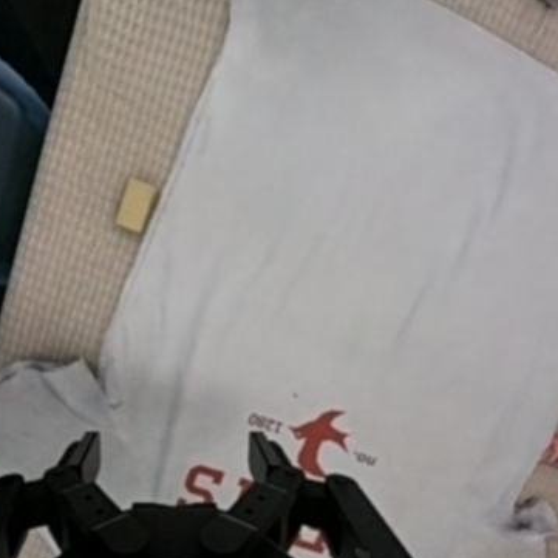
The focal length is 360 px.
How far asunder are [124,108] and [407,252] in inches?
11.67

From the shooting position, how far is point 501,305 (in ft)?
1.462

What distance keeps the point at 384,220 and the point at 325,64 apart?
14.6 cm

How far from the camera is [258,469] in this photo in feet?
0.523

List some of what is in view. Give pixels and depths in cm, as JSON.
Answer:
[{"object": "yellow block", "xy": [142, 195], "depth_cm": 31.3}]

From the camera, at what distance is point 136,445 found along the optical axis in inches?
12.50

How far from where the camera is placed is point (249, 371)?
1.173 feet

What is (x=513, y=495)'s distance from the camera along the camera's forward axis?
1.512 feet

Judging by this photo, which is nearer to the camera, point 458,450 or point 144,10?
point 144,10

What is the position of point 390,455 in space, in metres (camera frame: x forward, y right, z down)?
(0.411, 0.109, 0.200)

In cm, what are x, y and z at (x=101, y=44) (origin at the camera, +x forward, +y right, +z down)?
(31.4, -15.9, -19.4)

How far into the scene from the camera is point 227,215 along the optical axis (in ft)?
1.146

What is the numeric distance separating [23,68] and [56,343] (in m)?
0.485

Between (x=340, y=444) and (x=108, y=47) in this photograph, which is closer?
(x=108, y=47)

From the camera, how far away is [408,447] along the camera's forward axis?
418 mm

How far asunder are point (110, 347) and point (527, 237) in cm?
42.2

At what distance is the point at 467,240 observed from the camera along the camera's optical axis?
0.429m
